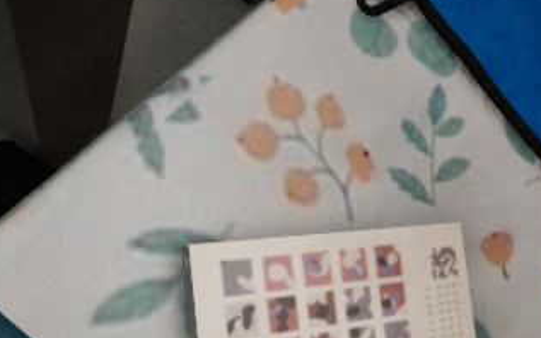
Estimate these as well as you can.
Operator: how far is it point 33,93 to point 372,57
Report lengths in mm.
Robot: 406 millimetres
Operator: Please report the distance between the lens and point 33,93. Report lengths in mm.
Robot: 592 millimetres
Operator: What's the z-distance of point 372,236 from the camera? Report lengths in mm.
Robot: 279 millimetres
